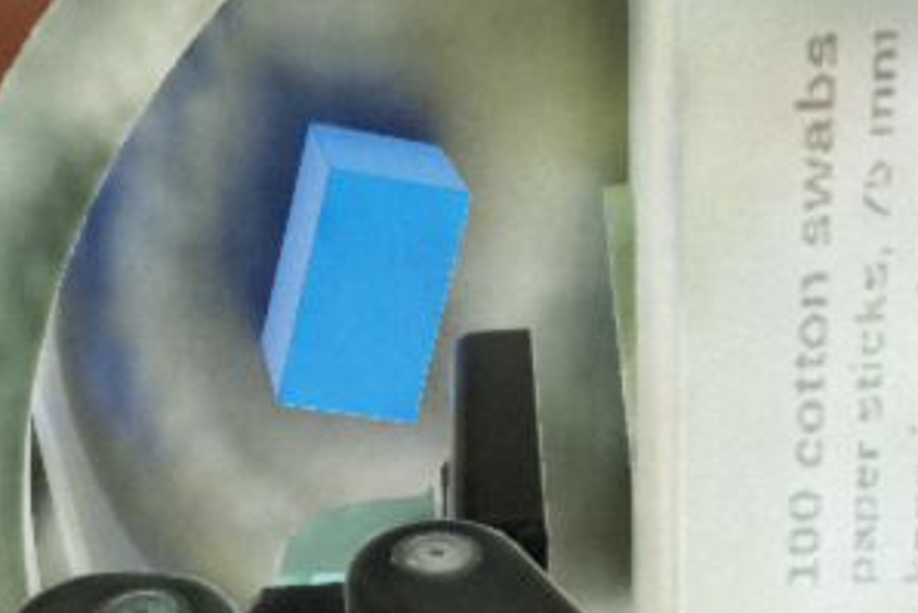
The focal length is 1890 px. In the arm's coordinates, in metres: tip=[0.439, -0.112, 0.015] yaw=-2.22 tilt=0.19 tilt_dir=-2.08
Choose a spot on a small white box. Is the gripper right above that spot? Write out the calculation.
Small white box: pixel (864, 540)
Going straight down, the gripper lands at: (809, 367)
Gap right in the picture: about 0.007 m
Gap up in the picture: about -0.019 m
Picture right, in the arm's axes = (cos(yaw), sin(yaw)) = (cos(-2.22), sin(-2.22)) = (-0.605, -0.797)
Picture up, in the arm's axes = (-sin(yaw), cos(yaw)) = (0.797, -0.605)
Move = gap right * picture right + gap up * picture up = 0.007 * (-0.605, -0.797) + (-0.019) * (0.797, -0.605) = (-0.019, 0.006) m
New position = tip + move = (0.439, -0.112) + (-0.019, 0.006) = (0.420, -0.106) m
Distance to move = sqrt((-0.019)^2 + 0.006^2) = 0.01992 m
Lined up (within 0.02 m)? 0.01992 < 0.02, so yes
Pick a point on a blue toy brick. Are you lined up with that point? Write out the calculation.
Blue toy brick: pixel (334, 272)
Going straight down, the gripper lands at: (809, 367)
Gap right in the picture: about -0.039 m
Gap up in the picture: about -0.001 m
Picture right, in the arm's axes = (cos(yaw), sin(yaw)) = (cos(-2.22), sin(-2.22)) = (-0.605, -0.797)
Picture up, in the arm's axes = (-sin(yaw), cos(yaw)) = (0.797, -0.605)
Move = gap right * picture right + gap up * picture up = -0.039 * (-0.605, -0.797) + (-0.001) * (0.797, -0.605) = (0.023, 0.032) m
New position = tip + move = (0.439, -0.112) + (0.023, 0.032) = (0.462, -0.080) m
Distance to move = sqrt(0.023^2 + 0.032^2) = 0.039 m
Lined up (within 0.02 m)? 0.039 >= 0.02, so no
